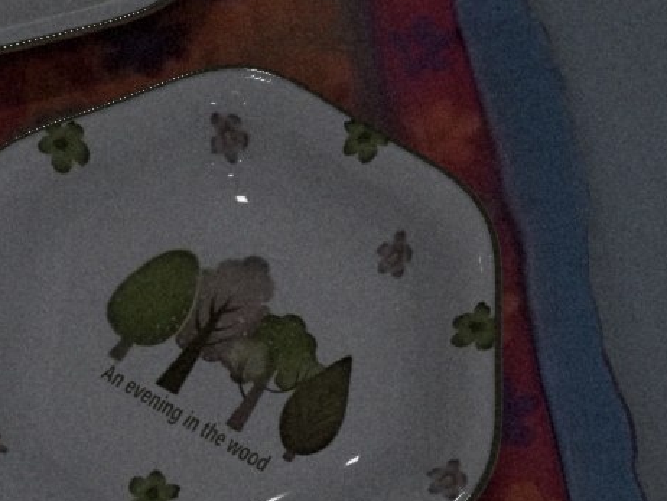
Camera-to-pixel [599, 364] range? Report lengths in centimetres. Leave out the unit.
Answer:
53.1
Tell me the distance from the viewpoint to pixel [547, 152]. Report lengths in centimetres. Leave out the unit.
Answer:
57.0
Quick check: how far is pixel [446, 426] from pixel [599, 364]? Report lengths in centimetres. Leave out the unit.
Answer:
7.6
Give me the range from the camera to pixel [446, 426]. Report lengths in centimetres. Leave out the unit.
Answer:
48.6
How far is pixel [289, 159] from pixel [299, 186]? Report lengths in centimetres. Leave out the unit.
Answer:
1.1
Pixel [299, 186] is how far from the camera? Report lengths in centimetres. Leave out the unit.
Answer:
53.7
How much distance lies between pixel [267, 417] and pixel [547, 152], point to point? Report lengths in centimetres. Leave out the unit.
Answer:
15.8
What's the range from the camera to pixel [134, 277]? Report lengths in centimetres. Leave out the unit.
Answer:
52.3
